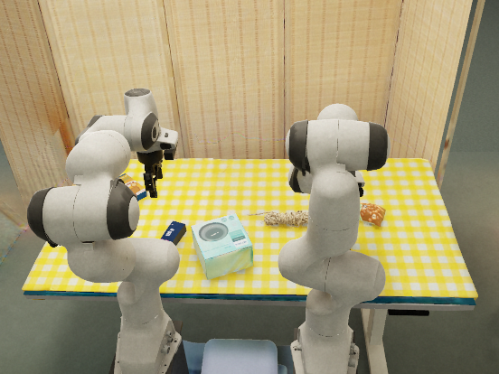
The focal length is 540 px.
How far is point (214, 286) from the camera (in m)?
1.70
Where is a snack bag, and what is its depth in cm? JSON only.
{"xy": [370, 210], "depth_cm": 186.8}
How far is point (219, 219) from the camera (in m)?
1.81
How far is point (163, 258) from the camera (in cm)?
130.2
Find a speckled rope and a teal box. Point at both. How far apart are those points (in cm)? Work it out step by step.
Speckled rope: at (304, 218), depth ≈ 187.5 cm
Teal box: at (229, 240), depth ≈ 172.2 cm
Difference in the image plane ≈ 26.6 cm
Depth difference = 187.5 - 172.2 = 15.3 cm
Total distance = √(difference in the image plane² + depth difference²) = √(26.6² + 15.3²) = 30.7 cm
